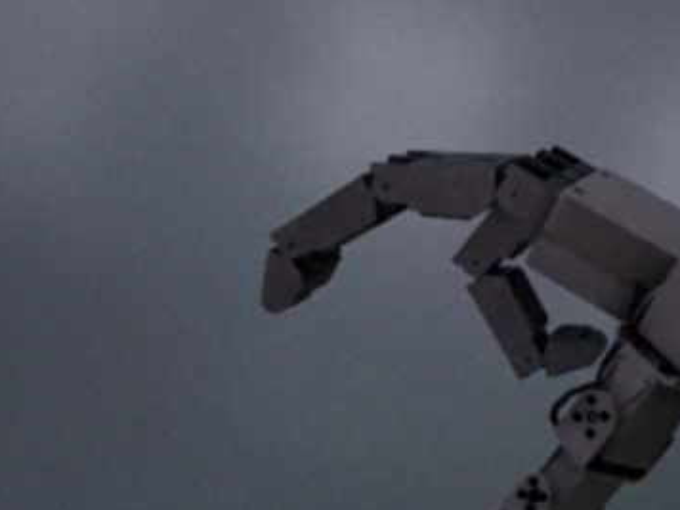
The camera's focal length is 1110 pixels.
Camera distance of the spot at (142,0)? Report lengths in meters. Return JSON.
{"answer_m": 1.84}
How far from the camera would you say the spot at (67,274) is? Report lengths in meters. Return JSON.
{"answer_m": 1.66}
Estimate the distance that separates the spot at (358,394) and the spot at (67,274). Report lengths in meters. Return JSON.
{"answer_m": 0.47}
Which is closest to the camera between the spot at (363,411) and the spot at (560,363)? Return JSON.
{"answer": "spot at (560,363)"}
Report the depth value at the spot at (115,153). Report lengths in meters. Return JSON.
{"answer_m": 1.73}
